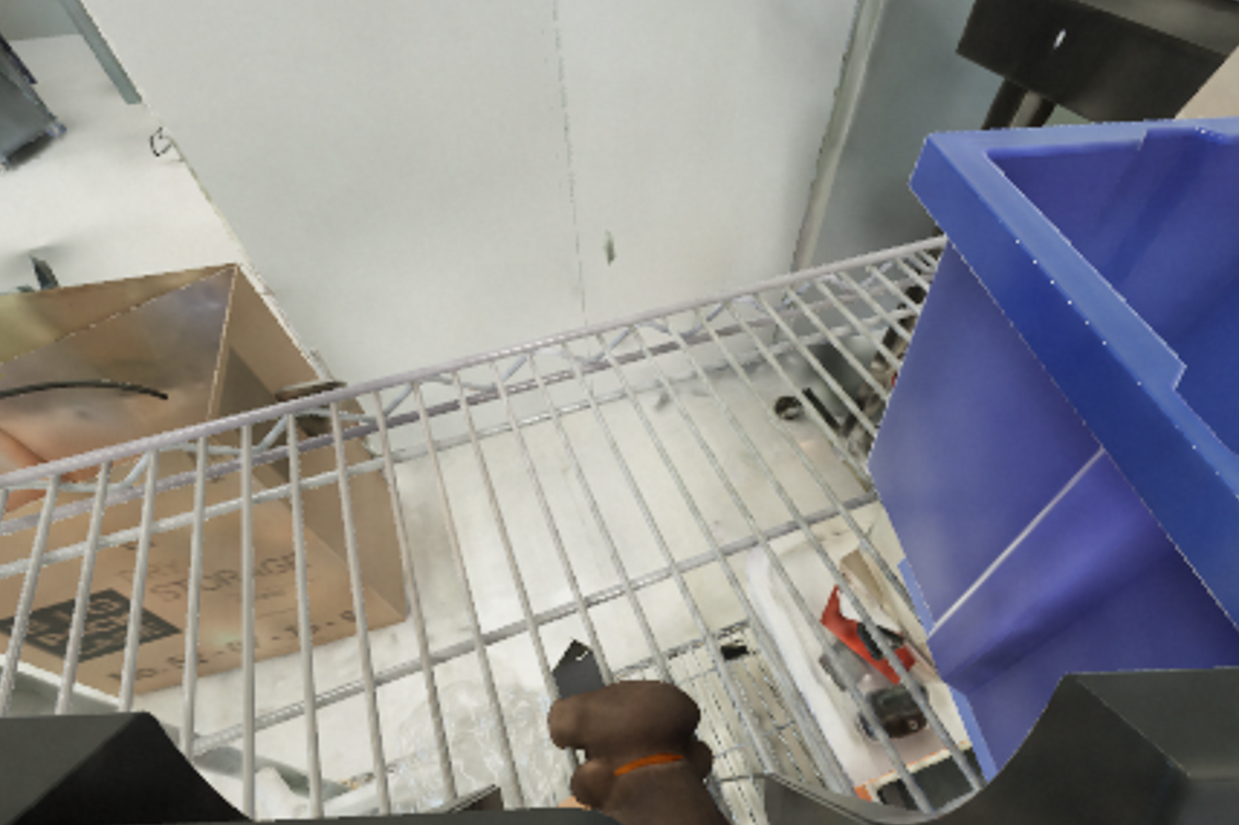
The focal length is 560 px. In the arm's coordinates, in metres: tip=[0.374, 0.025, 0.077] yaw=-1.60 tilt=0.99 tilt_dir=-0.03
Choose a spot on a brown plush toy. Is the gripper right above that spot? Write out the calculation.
Brown plush toy: pixel (635, 768)
Going straight down, the gripper lands at: (635, 803)
Offset right in the image ~ 0.000 m
Offset up in the image ~ 0.009 m
Image right, in the arm's axes = (cos(yaw), sin(yaw)) = (cos(-1.60), sin(-1.60)) = (-0.029, -1.000)
Image up, in the arm's axes = (-sin(yaw), cos(yaw)) = (1.000, -0.029)
Move = offset right * image right + offset up * image up = 0.000 * (-0.029, -1.000) + 0.009 * (1.000, -0.029) = (0.009, 0.000) m
Target = tip + move = (0.374, 0.025) + (0.009, 0.000) = (0.383, 0.025) m
Distance to move = sqrt(0.009**2 + 0.000**2) = 0.009 m
Lined up (within 0.02 m)? 0.009 < 0.02, so yes
